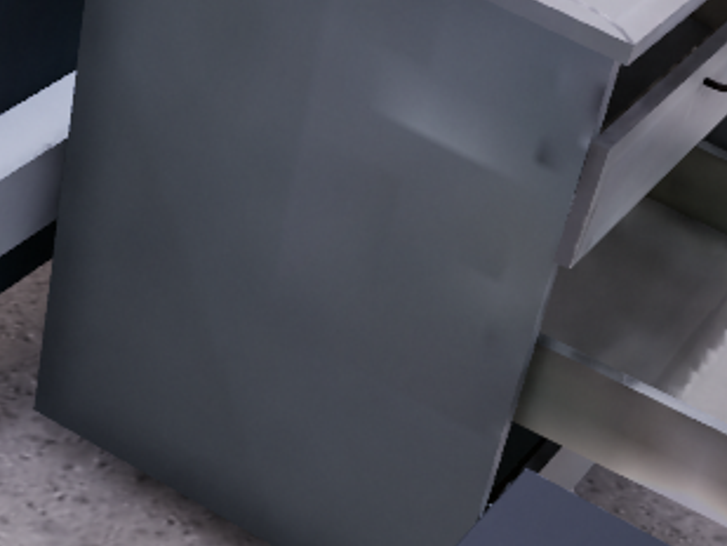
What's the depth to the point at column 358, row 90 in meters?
Around 2.14 metres.
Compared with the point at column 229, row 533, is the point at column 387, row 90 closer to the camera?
Yes.
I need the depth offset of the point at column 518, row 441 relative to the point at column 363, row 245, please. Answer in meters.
Around 0.39 metres.
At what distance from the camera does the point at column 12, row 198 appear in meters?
Around 2.40 metres.
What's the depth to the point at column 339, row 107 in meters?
Around 2.16 metres.
